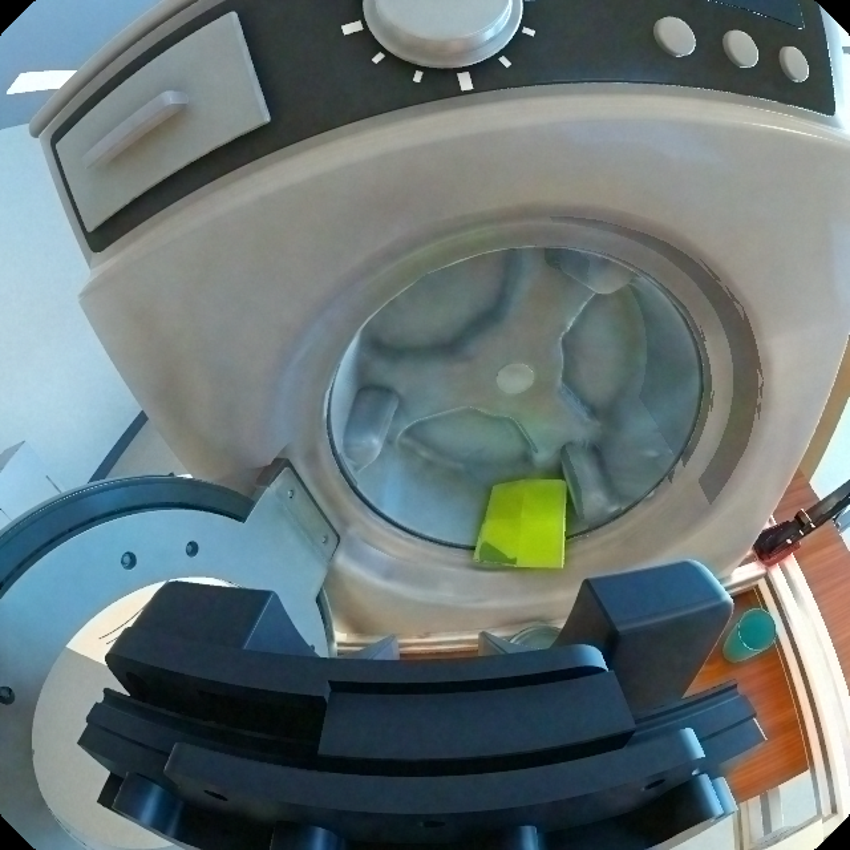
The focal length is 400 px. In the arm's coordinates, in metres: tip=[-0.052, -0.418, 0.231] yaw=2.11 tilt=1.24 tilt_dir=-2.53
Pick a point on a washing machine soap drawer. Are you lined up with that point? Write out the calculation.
Washing machine soap drawer: pixel (221, 108)
Spot straight below the gripper: (494, 717)
Error right in the image ≈ -0.027 m
Error up in the image ≈ 0.086 m
Image right, in the arm's axes = (cos(yaw), sin(yaw)) = (cos(2.11), sin(2.11)) = (-0.513, 0.858)
Image up, in the arm's axes = (-sin(yaw), cos(yaw)) = (-0.858, -0.513)
Move = error right × image right + error up × image up = -0.027 × (-0.513, 0.858) + 0.086 × (-0.858, -0.513) = (-0.060, -0.067) m
Goal = tip + move = (-0.052, -0.418) + (-0.060, -0.067) = (-0.112, -0.485) m
Distance to move = √((-0.060)² + (-0.067)²) = 0.090 m
Lined up (within 0.02 m)? 0.090 ≥ 0.02, so no
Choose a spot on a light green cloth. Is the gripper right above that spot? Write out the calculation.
Light green cloth: pixel (508, 527)
Spot straight below the gripper: (494, 717)
Error right in the image ≈ 0.037 m
Error up in the image ≈ 0.120 m
Image right, in the arm's axes = (cos(yaw), sin(yaw)) = (cos(2.11), sin(2.11)) = (-0.513, 0.858)
Image up, in the arm's axes = (-sin(yaw), cos(yaw)) = (-0.858, -0.513)
Move = error right × image right + error up × image up = 0.037 × (-0.513, 0.858) + 0.120 × (-0.858, -0.513) = (-0.122, -0.030) m
Goal = tip + move = (-0.052, -0.418) + (-0.122, -0.030) = (-0.174, -0.448) m
Distance to move = √((-0.122)² + (-0.030)²) = 0.126 m
Lined up (within 0.02 m)? 0.126 ≥ 0.02, so no
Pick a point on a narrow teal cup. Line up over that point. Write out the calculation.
Narrow teal cup: pixel (743, 646)
Spot straight below the gripper: (494, 717)
Error right in the image ≈ 0.214 m
Error up in the image ≈ -0.008 m, after correcting for the viewing angle (in raw pixels, the point is above the landing spot)
Image right, in the arm's axes = (cos(yaw), sin(yaw)) = (cos(2.11), sin(2.11)) = (-0.513, 0.858)
Image up, in the arm's axes = (-sin(yaw), cos(yaw)) = (-0.858, -0.513)
Move = error right × image right + error up × image up = 0.214 × (-0.513, 0.858) + (-0.008) × (-0.858, -0.513) = (-0.103, 0.188) m
Goal = tip + move = (-0.052, -0.418) + (-0.103, 0.188) = (-0.155, -0.230) m
Distance to move = √((-0.103)² + 0.188²) = 0.214 m
Lined up to begin with (within 0.02 m)? 0.214 ≥ 0.02, so no
